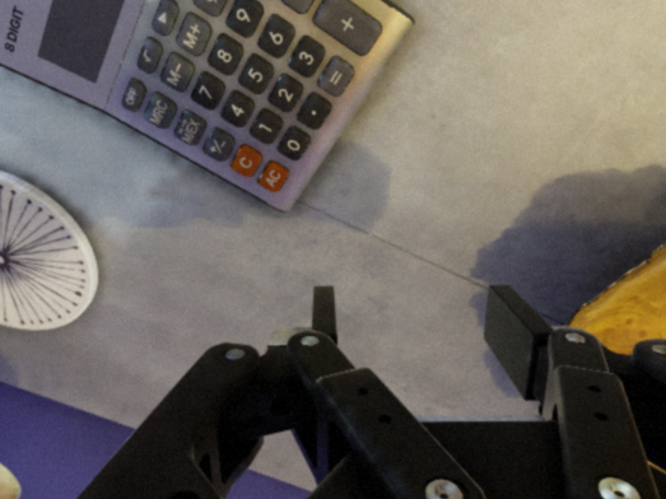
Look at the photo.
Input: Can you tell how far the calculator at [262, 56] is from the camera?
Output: 18.8 centimeters
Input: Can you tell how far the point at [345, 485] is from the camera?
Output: 7.9 centimeters
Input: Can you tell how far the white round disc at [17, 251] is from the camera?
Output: 25.4 centimeters
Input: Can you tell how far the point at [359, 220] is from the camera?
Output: 23.8 centimeters
